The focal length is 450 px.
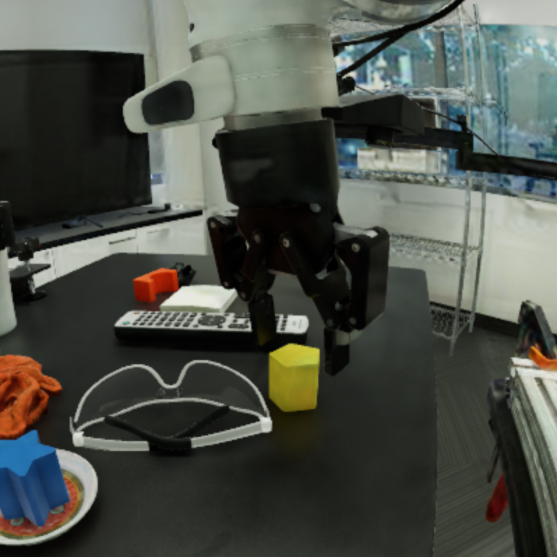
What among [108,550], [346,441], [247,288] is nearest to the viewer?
[108,550]

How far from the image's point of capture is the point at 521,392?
0.365 meters

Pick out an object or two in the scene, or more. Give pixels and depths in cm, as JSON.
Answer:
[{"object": "blue block", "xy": [24, 476], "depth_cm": 18.8}, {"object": "plate", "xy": [85, 483], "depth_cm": 23.4}, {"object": "clear safety glasses", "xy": [207, 390], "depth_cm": 34.1}, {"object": "yellow block", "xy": [295, 381], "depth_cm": 32.9}]

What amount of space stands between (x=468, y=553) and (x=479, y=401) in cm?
91.6

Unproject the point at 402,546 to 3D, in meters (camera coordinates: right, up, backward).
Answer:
(0.073, -0.138, -0.207)

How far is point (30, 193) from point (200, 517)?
195.2cm

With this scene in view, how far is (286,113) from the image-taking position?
24.7cm

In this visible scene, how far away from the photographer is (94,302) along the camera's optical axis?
58.7 cm

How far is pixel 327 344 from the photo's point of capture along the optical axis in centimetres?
30.1

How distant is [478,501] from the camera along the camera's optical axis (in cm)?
127.8

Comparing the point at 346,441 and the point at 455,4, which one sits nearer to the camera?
the point at 455,4

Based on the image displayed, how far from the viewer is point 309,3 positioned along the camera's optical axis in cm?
22.5

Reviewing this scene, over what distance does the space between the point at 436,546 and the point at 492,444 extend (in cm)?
61.4

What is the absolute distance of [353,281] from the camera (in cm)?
26.4

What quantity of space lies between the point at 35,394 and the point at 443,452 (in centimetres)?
157.4

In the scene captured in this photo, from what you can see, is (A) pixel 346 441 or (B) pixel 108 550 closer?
(B) pixel 108 550

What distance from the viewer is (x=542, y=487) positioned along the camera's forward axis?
266mm

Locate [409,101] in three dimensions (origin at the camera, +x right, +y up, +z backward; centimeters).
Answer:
(9.3, 12.1, -28.8)
